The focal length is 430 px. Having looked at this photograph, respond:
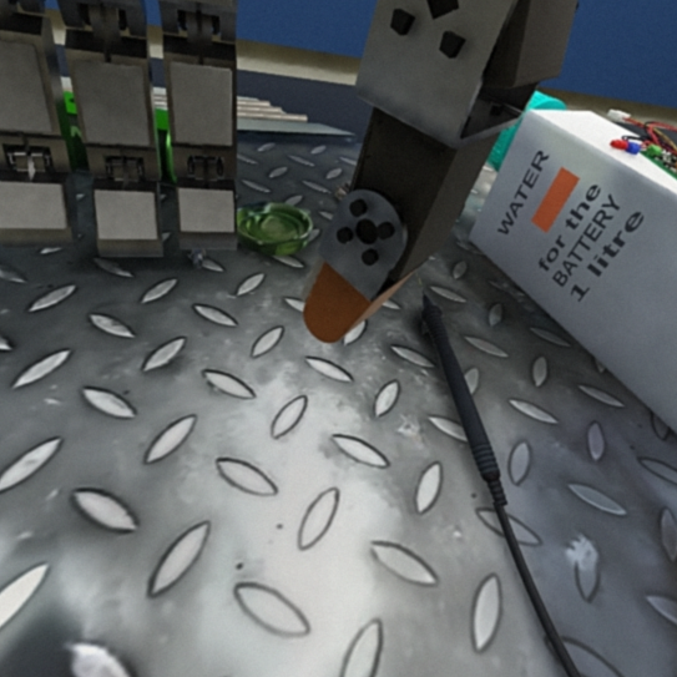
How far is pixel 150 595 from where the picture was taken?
5.48 inches

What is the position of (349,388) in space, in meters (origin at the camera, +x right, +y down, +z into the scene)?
(0.006, 0.024, 0.211)

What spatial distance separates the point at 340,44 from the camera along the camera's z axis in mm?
648

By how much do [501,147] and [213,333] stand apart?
22.5 cm

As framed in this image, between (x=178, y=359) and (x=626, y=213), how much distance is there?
238 mm

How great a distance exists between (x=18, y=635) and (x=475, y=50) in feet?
0.605

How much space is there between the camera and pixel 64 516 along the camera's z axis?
5.91 inches

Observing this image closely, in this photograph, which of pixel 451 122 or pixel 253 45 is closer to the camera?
pixel 451 122

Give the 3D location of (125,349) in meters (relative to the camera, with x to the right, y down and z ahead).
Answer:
(-0.100, 0.005, 0.203)

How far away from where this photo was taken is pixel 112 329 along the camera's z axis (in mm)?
209

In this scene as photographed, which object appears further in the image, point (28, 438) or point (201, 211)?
point (201, 211)

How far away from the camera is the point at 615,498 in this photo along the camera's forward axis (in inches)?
7.66

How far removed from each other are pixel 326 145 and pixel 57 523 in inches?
14.50

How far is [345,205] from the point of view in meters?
0.102

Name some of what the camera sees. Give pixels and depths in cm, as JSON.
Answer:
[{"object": "green glass cup", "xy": [273, 237], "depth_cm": 28.0}, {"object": "black multimeter probe", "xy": [484, 451], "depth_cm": 18.7}]

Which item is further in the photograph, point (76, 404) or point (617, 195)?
point (617, 195)

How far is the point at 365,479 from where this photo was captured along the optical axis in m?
0.179

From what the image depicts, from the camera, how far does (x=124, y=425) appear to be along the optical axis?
6.95 inches
